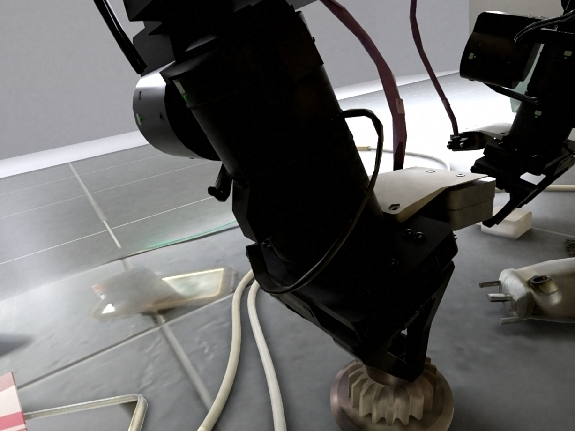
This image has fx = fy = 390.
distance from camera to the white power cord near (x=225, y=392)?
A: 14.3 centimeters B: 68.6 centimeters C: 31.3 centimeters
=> C
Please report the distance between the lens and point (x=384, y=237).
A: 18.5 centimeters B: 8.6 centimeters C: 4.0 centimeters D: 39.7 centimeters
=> A
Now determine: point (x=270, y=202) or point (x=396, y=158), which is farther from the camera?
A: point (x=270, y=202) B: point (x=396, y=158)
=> B
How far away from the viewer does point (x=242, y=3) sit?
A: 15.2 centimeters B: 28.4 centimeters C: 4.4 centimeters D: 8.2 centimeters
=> A
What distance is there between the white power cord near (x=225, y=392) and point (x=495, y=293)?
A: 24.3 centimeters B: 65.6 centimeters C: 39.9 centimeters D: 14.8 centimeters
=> A
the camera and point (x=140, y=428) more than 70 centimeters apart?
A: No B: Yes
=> A
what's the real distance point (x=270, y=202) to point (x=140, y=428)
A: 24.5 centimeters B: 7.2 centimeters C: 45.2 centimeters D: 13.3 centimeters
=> A
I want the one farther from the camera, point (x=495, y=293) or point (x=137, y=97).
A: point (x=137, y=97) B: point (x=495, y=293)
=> B
